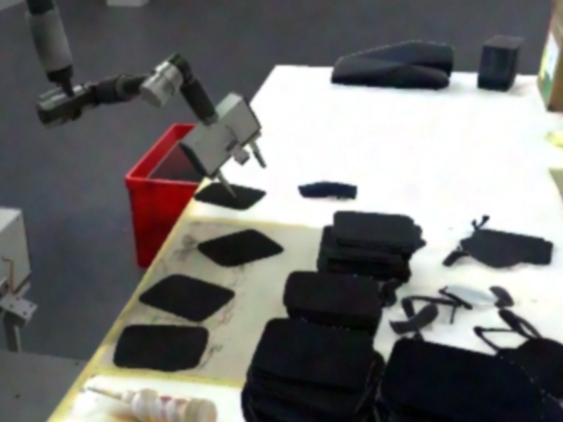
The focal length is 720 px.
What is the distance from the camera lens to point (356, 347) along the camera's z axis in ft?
2.99

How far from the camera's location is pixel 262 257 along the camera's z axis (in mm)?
1287

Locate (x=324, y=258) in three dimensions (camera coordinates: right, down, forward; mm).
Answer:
(72, 87, 1273)

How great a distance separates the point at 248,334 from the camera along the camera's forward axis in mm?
1067

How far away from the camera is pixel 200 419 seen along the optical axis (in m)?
0.82

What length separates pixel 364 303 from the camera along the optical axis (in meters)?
1.06

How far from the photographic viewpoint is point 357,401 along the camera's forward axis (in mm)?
832

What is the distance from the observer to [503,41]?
233.6cm

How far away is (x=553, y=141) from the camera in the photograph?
74.30 inches

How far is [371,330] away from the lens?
41.15 inches
